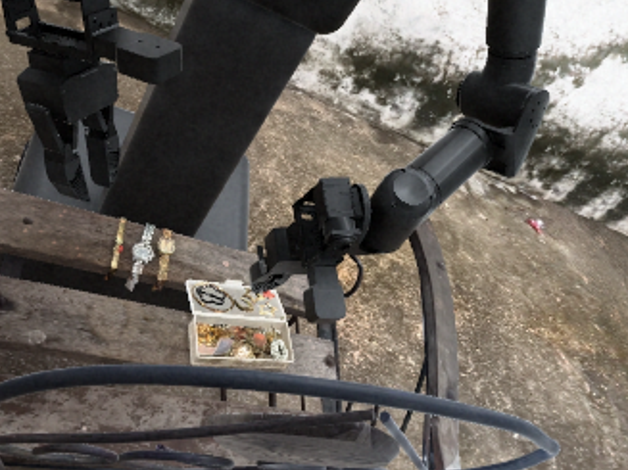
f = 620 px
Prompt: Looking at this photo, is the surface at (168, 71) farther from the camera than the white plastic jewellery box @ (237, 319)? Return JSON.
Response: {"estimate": false}

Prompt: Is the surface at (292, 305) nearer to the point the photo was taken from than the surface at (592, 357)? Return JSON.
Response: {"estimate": true}

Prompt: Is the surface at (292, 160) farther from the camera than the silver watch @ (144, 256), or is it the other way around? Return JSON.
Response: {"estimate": "surface at (292, 160)"}

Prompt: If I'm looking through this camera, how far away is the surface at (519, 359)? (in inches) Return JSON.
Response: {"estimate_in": 79.5}

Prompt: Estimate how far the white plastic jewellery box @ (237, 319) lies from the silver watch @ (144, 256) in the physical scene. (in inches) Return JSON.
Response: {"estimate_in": 6.7}

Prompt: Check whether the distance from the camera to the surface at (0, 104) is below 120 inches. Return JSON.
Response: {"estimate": true}

